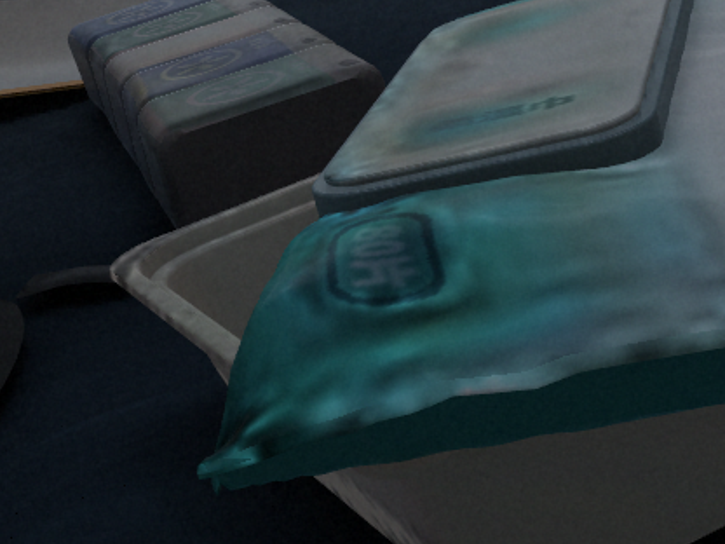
* **the spot at [325, 63] camera distance (metres):** 0.601
* **lens-to-spot at [230, 283] distance (metres):** 0.438
* **the spot at [485, 361] range from camera (metres):** 0.253
